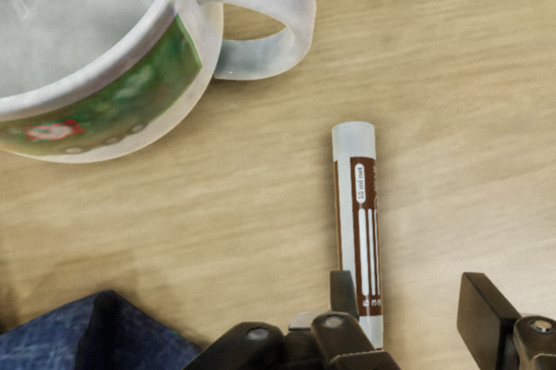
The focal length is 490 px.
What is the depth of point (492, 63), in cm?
22.4
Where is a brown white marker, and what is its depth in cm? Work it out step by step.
Pixel: (362, 138)
Endpoints: (336, 235), (378, 234)
Size in the image = sqrt((378 - 336)^2 + (235 - 234)^2) = 42 px
True size: about 1.7 cm
Distance = focal length * true size / size in the image = 490 * 1.7 / 42 = 19.8 cm
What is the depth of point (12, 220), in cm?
21.3
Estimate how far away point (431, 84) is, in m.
0.22
